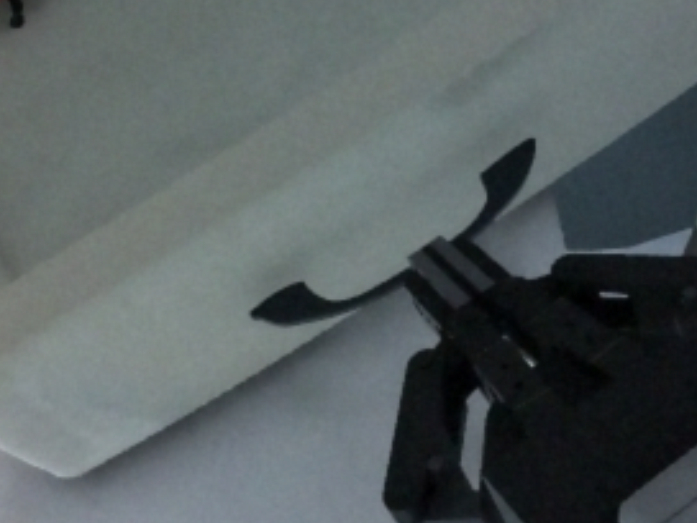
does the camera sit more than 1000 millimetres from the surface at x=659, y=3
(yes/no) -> no
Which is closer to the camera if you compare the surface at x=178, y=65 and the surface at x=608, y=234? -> the surface at x=178, y=65
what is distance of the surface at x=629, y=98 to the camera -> 525 millimetres
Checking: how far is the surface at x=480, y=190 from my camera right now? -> 511 millimetres
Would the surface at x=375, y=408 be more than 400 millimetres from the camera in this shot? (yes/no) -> yes
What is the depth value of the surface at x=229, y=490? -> 531 millimetres
